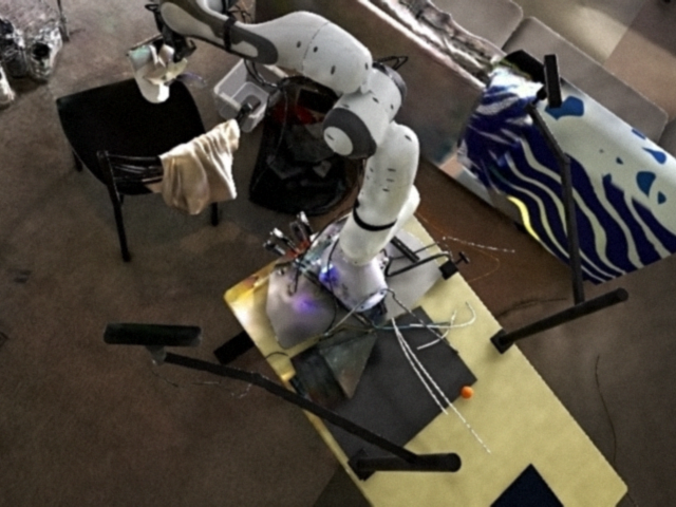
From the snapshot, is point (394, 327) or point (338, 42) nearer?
point (338, 42)

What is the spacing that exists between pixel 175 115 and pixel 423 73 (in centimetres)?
97.0

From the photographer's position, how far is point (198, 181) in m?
1.665

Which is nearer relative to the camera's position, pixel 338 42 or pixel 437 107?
pixel 338 42

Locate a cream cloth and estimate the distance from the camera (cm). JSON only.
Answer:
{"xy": [185, 179], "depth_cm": 164.9}

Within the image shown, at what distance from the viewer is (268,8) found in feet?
8.119

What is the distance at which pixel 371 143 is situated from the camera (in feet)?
3.604

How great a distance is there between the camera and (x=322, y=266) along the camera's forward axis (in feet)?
5.437

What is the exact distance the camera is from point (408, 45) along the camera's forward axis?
7.011 feet

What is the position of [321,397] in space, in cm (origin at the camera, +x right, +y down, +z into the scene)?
(-4.6, 40.7, 158.5)

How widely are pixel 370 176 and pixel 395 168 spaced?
7.6 centimetres

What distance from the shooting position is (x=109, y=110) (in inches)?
79.66

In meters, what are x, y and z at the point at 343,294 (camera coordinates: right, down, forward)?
(0.017, 0.119, 1.650)

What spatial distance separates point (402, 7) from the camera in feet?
6.930

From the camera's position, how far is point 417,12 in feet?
6.929

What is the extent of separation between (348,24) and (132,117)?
91.6 cm

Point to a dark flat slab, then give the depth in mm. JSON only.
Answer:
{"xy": [344, 356], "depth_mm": 1627}

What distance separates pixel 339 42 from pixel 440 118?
56.87 inches

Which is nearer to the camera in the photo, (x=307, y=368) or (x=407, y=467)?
(x=407, y=467)
